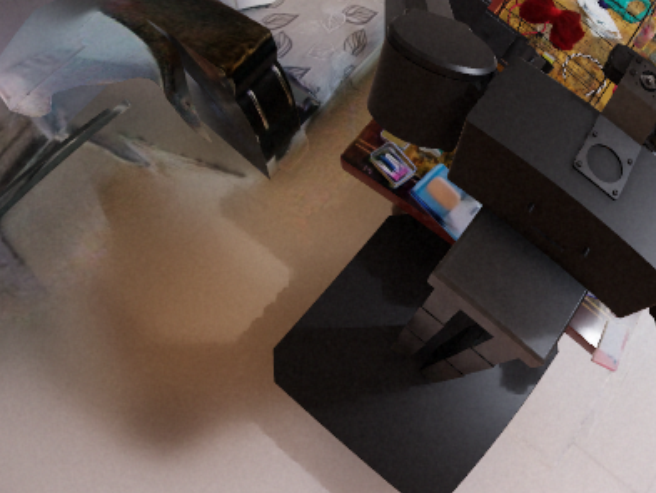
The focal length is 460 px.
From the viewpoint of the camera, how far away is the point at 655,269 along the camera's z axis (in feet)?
1.101

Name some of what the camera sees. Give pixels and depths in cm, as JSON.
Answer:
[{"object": "red velvet bow", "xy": [568, 20], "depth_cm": 87.1}, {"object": "black wire rack", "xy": [648, 25], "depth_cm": 69.0}, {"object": "small open box", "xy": [394, 169], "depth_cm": 102.6}]

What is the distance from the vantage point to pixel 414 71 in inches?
16.30

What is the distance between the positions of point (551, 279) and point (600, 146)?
0.499 feet

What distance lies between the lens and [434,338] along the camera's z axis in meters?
1.147

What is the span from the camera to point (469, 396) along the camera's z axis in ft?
3.580

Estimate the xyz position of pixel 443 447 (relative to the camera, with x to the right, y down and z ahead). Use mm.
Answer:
(302, 499, 1055)

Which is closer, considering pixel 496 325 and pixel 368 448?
pixel 496 325

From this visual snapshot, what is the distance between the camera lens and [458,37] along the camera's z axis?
1.451ft

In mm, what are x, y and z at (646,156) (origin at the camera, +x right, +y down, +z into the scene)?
(315, -88, 369)

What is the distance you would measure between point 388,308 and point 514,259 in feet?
2.400

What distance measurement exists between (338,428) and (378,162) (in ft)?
2.147

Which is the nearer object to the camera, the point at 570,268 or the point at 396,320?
the point at 570,268

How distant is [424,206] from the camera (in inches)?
38.92

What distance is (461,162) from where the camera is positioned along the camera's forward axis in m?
0.452

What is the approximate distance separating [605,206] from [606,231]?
22 mm

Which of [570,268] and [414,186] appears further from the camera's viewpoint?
[414,186]

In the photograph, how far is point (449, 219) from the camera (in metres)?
0.969
